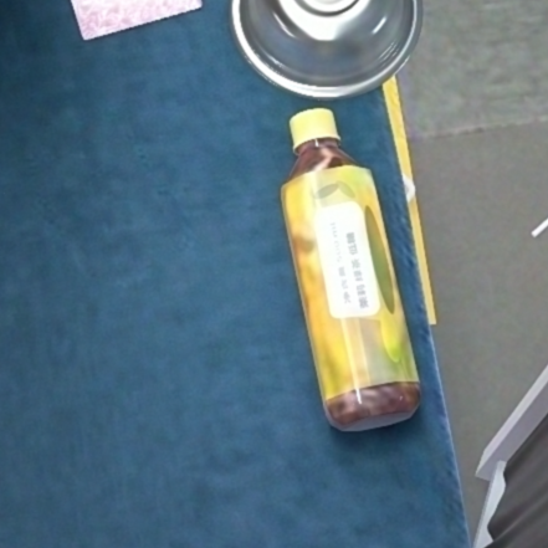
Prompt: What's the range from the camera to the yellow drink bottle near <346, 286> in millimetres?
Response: Measured from the camera, the yellow drink bottle near <346, 286> is 940 mm away.

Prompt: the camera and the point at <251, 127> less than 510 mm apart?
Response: No

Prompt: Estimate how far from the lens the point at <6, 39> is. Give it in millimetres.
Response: Measured from the camera, the point at <6, 39> is 1055 mm away.

